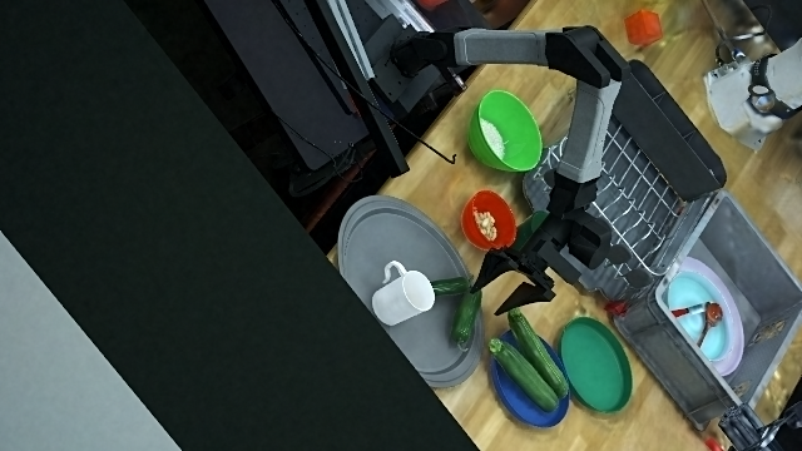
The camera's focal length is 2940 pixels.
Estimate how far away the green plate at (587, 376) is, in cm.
533.2
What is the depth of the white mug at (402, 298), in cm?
506.1
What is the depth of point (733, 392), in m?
5.391
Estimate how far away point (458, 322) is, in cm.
507.2
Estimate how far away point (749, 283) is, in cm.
570.9
